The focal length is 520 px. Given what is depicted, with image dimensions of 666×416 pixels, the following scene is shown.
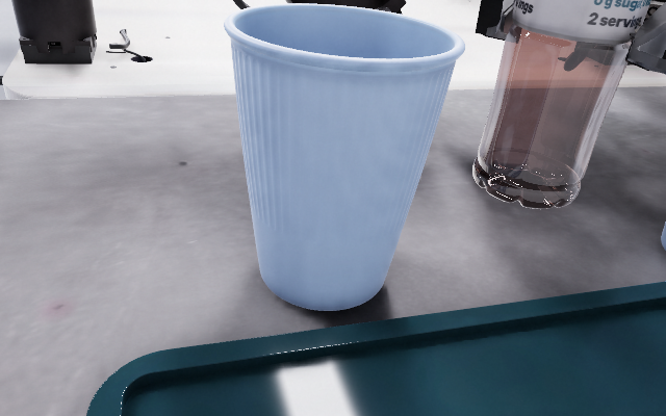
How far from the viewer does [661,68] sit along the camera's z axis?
0.281 meters

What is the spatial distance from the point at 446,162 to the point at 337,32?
6.22 inches

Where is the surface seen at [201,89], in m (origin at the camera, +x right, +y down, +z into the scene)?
(-0.108, -0.097, 0.431)

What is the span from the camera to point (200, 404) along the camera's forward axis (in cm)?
16.8

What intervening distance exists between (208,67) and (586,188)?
0.328m

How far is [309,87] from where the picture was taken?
0.157 metres

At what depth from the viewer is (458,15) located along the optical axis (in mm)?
764

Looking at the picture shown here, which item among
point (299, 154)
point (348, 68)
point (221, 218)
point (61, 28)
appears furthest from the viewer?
point (61, 28)

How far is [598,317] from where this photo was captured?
222 mm

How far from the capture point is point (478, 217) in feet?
0.966

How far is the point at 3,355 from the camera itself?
184 millimetres

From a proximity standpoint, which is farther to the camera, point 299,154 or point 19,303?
point 19,303

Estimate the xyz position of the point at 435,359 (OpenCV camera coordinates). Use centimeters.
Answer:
(3.8, 5.6, 19.4)

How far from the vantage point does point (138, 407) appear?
0.166 m

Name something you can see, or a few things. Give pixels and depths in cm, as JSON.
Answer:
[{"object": "blue cup", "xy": [315, 170], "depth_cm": 17.3}]

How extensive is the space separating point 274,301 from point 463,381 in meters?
0.082

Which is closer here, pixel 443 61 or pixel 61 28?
pixel 443 61

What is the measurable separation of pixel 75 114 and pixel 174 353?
0.835 ft
